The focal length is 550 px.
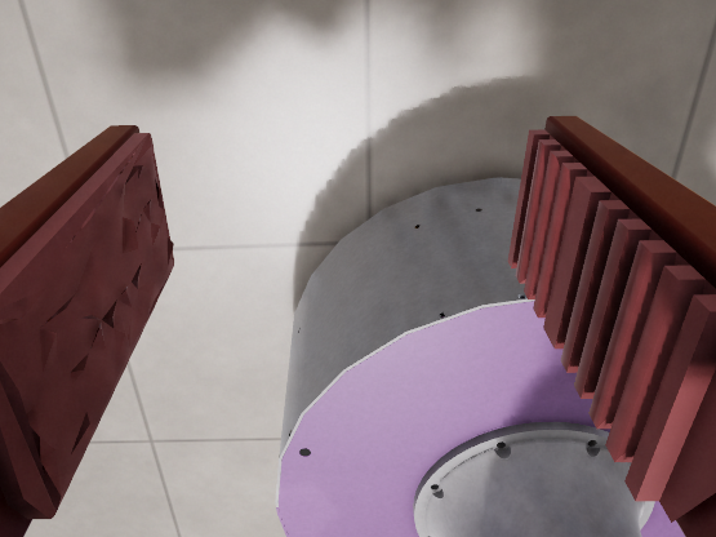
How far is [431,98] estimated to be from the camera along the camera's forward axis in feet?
2.252

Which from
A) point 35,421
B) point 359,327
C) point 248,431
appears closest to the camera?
point 35,421

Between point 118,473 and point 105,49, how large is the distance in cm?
78.2

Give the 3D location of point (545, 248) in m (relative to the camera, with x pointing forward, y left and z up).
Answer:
(0.069, -0.022, 0.003)

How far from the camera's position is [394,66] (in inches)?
26.12

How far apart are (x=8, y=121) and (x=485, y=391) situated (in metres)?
0.661

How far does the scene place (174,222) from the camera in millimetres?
763

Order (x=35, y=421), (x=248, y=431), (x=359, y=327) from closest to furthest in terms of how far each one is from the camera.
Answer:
(x=35, y=421), (x=359, y=327), (x=248, y=431)

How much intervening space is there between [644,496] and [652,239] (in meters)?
0.022

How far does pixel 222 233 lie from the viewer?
0.774m

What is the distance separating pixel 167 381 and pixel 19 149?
1.415 ft

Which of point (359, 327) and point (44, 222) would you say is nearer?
point (44, 222)

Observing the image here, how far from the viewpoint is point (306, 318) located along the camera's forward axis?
690mm

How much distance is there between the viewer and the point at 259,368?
0.911m

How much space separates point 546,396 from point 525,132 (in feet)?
1.121

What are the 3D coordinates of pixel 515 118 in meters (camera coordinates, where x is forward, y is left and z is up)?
(0.705, -0.195, 0.189)

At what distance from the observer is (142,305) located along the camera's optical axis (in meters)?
0.068

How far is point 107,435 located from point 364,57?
31.24 inches

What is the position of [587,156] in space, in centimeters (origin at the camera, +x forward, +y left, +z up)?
(6.4, -2.6, 1.3)

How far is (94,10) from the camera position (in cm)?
61.3

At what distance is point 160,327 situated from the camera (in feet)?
2.819
